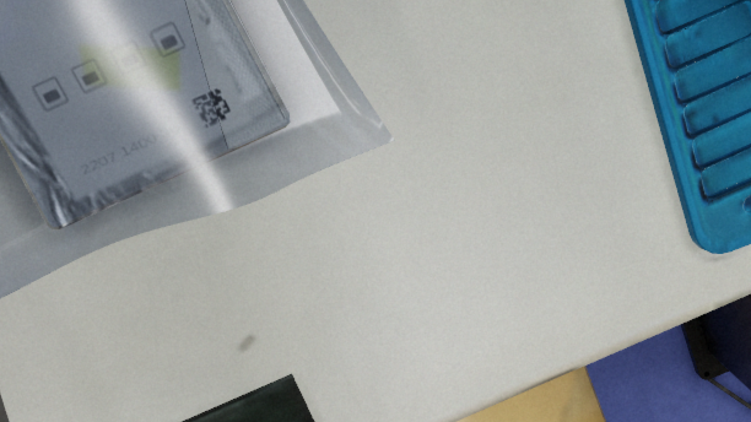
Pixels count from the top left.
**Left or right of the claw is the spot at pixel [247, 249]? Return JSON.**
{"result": "left"}

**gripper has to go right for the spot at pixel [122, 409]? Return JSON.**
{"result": false}

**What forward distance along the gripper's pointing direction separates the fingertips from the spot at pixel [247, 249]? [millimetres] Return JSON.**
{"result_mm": 86}

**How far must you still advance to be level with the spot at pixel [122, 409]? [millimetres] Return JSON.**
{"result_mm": 77}

